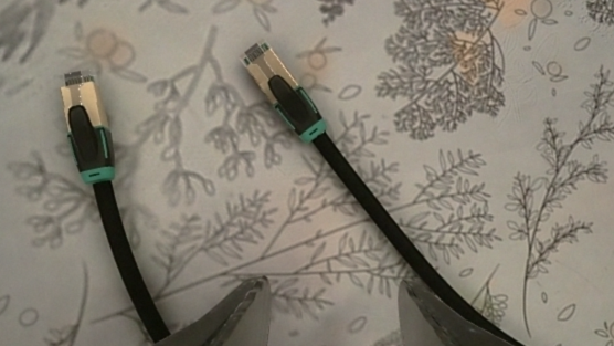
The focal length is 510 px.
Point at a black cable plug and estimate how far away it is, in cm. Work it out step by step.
Location: (90, 124)
Edge pixels: (73, 70), (100, 181)
Size in pixels = sqrt((100 - 73)^2 + (181 - 70)^2) = 114 px
Actual size: about 4.0 cm
Distance = focal length * actual size / size in pixels = 510 * 4.0 / 114 = 17.9 cm
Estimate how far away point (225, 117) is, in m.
0.192
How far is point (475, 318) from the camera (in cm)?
19.1
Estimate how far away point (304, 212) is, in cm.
19.3
